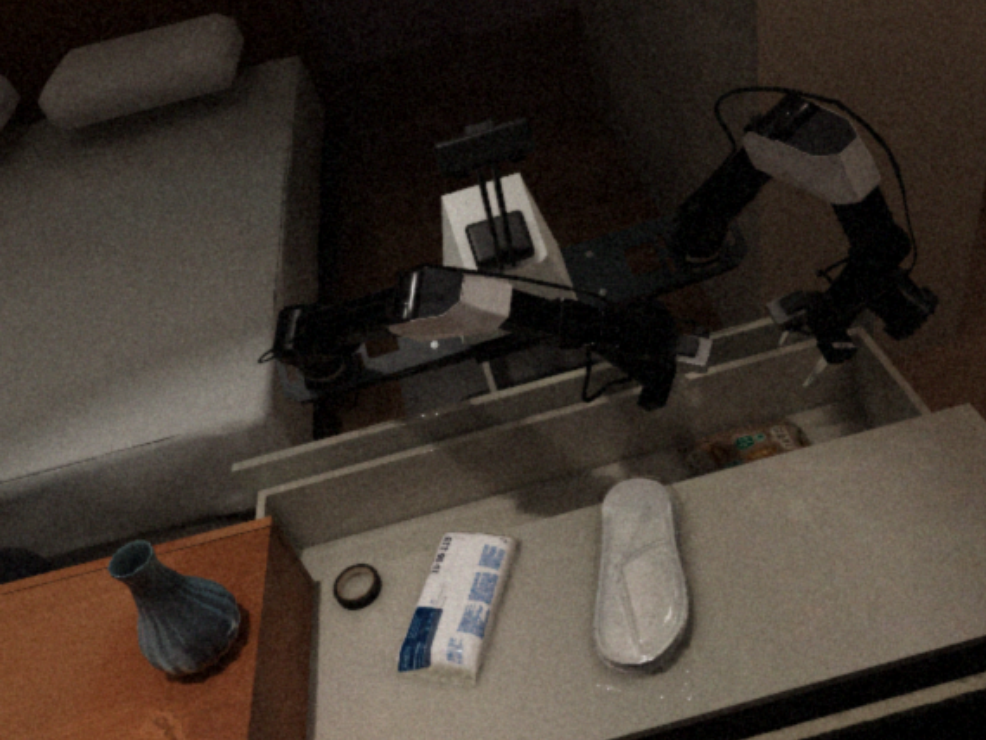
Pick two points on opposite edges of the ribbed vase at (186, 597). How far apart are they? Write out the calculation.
Physical size: about 8.9 cm
Edge pixels: (138, 617), (220, 584)
Size in the image = sqrt((220 - 138)^2 + (617 - 584)^2) = 88 px
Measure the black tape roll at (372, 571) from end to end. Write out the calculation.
Physical size: about 6.4 cm
Edge pixels: (339, 604), (375, 569)
Size in the image = sqrt((375 - 339)^2 + (604 - 569)^2) = 50 px
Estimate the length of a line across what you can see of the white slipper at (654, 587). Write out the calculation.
Physical size: about 13.0 cm
Edge pixels: (591, 589), (698, 586)
Size in the image = sqrt((698 - 591)^2 + (589 - 586)^2) = 107 px
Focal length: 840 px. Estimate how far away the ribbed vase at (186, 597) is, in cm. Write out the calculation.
Distance = focal length * physical size / size in the image = 840 * 8.9 / 88 = 85.0 cm
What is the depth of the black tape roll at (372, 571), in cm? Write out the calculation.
Distance = focal length * physical size / size in the image = 840 * 6.4 / 50 = 107.5 cm
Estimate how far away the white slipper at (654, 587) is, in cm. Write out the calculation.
Distance = focal length * physical size / size in the image = 840 * 13.0 / 107 = 102.1 cm
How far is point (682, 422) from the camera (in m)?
1.45
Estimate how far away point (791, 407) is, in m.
1.48
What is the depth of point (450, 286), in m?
1.01
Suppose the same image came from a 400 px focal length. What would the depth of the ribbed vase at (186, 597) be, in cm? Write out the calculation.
Distance = focal length * physical size / size in the image = 400 * 8.9 / 88 = 40.5 cm
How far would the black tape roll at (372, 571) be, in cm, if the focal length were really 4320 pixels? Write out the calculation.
Distance = focal length * physical size / size in the image = 4320 * 6.4 / 50 = 553.0 cm
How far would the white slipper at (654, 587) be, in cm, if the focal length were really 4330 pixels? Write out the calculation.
Distance = focal length * physical size / size in the image = 4330 * 13.0 / 107 = 526.1 cm
